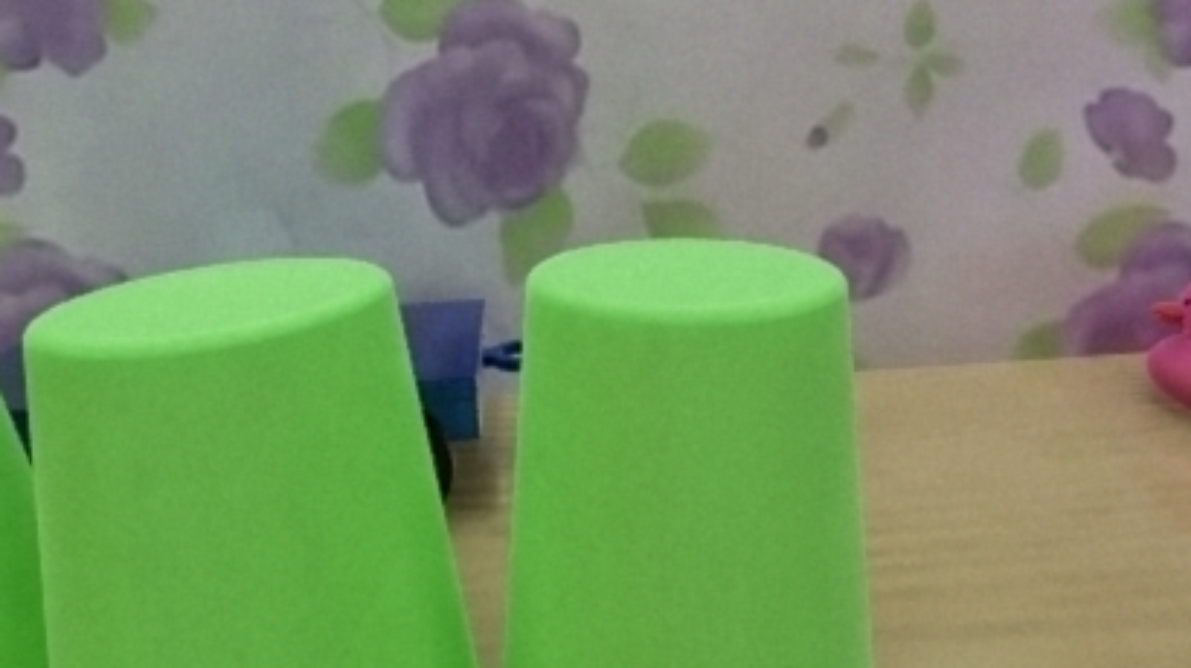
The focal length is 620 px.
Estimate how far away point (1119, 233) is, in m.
0.258
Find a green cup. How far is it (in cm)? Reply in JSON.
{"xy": [672, 480], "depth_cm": 6.8}
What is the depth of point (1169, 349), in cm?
21.4
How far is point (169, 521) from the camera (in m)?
0.065
